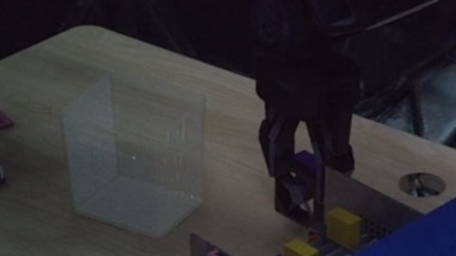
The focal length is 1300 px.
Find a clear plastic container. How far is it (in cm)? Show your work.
Position in the image: (132, 166)
Opposite edges: (129, 229), (132, 75)
Size in the image = √((132 - 129)² + (229 - 75)²) = 154 px
True size ≈ 15.0 cm
Distance = focal length · true size / size in the image = 1300 · 15.0 / 154 = 126.6 cm
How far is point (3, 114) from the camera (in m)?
1.41
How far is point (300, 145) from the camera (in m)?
1.39
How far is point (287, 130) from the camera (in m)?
1.20
